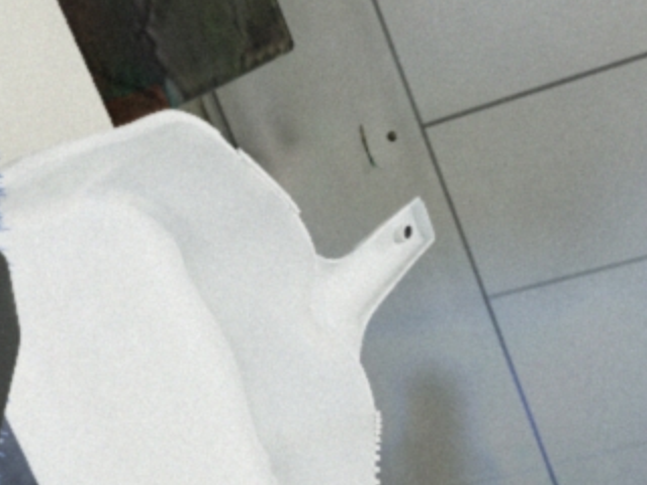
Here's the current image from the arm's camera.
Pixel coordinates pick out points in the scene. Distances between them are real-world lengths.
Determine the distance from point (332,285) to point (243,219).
6.5cm.
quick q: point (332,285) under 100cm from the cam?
Yes.
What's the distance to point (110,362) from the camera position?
48.2cm.
